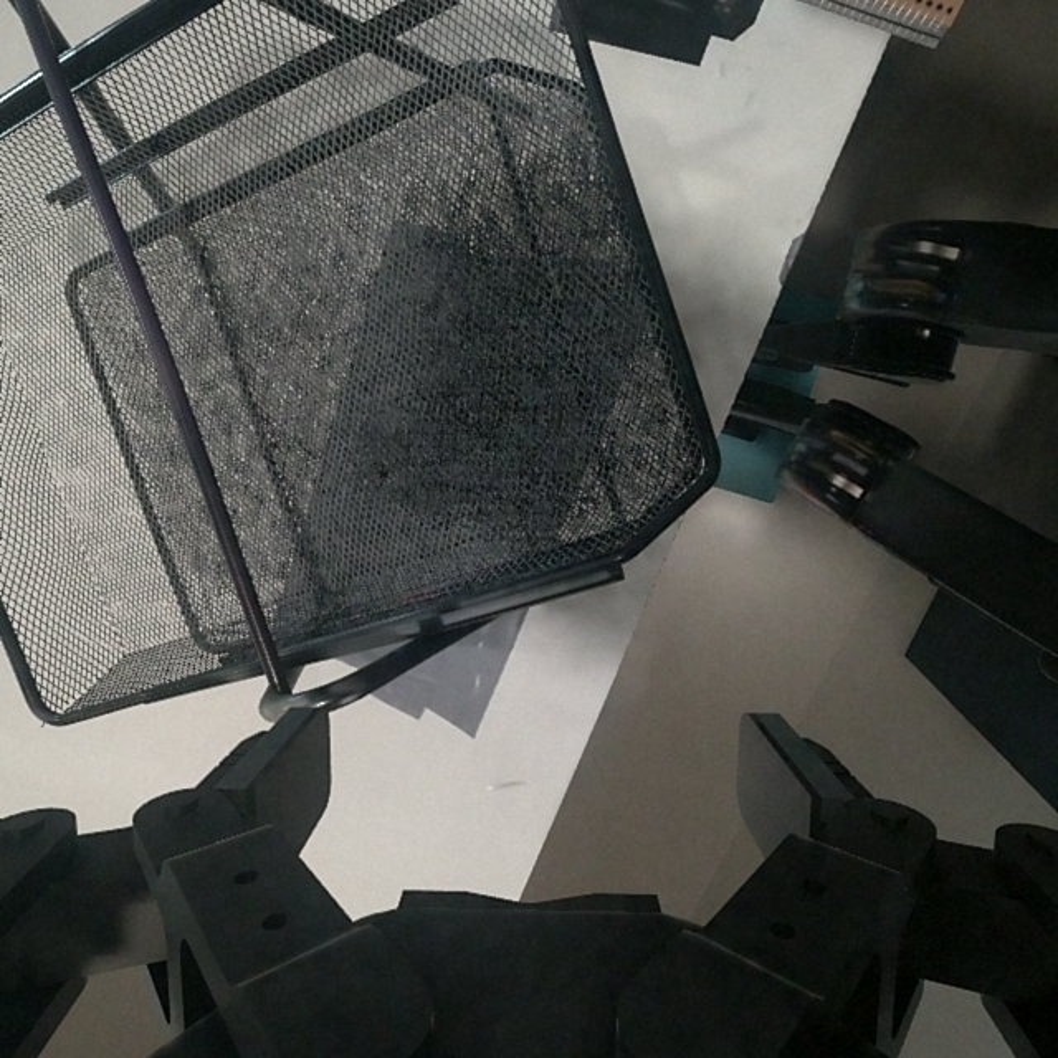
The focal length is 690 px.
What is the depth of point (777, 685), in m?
1.20
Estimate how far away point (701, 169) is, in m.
0.43
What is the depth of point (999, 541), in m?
0.59
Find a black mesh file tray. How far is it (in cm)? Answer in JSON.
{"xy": [273, 658], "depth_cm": 26.5}
